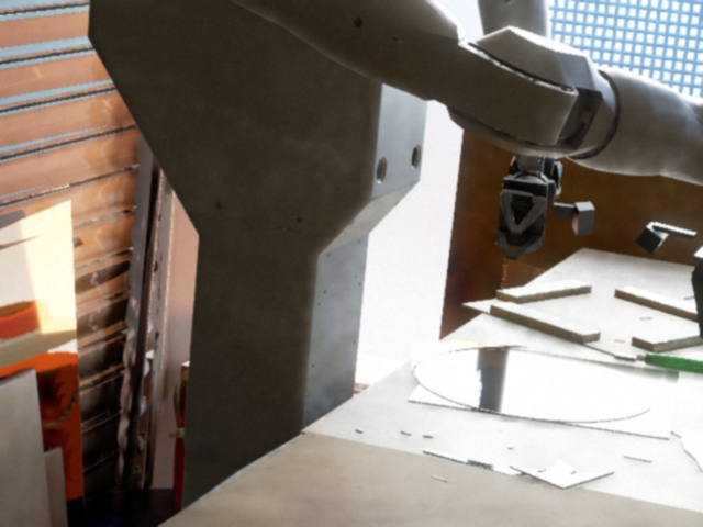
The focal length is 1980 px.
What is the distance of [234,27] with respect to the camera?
7.625ft

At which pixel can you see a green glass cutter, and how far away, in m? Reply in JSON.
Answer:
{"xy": [684, 363], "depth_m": 2.694}

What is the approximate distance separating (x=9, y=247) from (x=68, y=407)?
13.26 inches

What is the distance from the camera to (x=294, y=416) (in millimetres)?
2385

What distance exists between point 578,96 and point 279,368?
60.7 cm

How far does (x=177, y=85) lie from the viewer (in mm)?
2365

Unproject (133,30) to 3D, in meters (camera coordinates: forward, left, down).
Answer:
(2.373, 0.261, -0.279)

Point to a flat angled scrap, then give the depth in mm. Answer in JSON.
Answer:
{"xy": [453, 458], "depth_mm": 2236}

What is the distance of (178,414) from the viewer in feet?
11.513

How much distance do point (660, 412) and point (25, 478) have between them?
3.960ft

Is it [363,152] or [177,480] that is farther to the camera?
[177,480]

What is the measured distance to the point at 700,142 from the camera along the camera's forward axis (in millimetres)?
2075

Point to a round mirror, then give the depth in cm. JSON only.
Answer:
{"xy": [461, 374], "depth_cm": 256.7}

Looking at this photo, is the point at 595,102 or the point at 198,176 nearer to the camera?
the point at 595,102

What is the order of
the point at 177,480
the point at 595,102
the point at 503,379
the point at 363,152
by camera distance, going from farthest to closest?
the point at 177,480
the point at 503,379
the point at 363,152
the point at 595,102

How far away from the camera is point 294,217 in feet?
7.672

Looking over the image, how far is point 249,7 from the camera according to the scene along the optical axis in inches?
82.32

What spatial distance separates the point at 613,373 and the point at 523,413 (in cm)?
25.8

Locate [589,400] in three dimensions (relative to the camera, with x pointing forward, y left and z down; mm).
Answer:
(2506, -301, 173)

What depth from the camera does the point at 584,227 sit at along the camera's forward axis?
9.511ft
